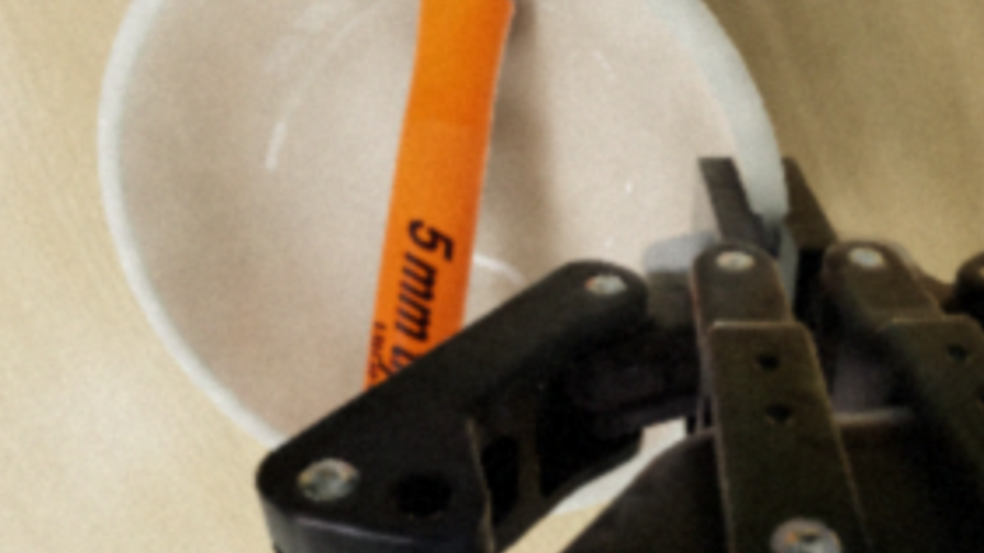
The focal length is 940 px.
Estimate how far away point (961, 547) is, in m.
0.079
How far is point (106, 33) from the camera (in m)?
0.267
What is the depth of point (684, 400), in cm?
12.6
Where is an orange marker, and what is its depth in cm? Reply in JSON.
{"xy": [442, 194], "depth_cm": 17.3}
